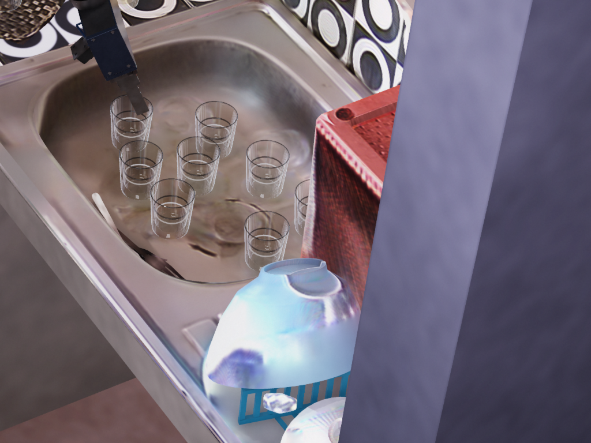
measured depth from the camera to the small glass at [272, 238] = 8.7 ft
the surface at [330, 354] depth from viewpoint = 7.6 ft
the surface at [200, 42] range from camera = 9.4 ft
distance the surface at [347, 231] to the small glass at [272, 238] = 1.0 ft
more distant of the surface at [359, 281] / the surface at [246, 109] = The surface at [246, 109]
